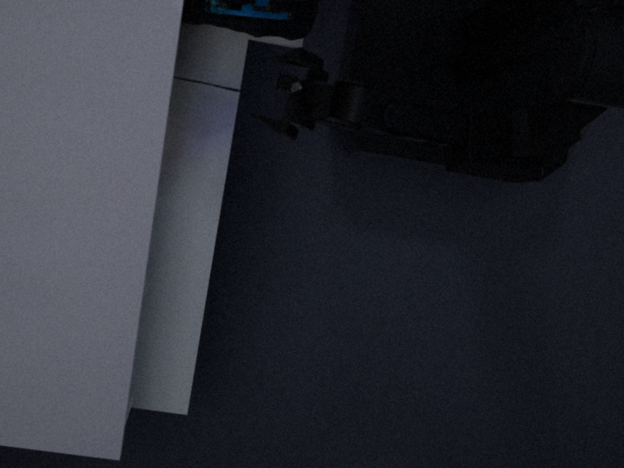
Q: distance camera the point at (552, 305)
Measure in m. Answer in a sentence.
A: In camera coordinates, the point at (552, 305) has a depth of 2.63 meters.
Q: Tell me if the point at (513, 261) is nearer to the camera than 6 meters. Write 1 for yes and 0 for no.
A: 1
Q: What's the depth of the point at (391, 19) in this frame? Measure in m. Answer in a sentence.
A: The depth at the point at (391, 19) is 2.28 meters.
Q: I want to know how far the point at (394, 270) is from the camera. Measure in m. Answer in a sentence.
A: The distance between the lens and the point at (394, 270) is 2.57 meters.
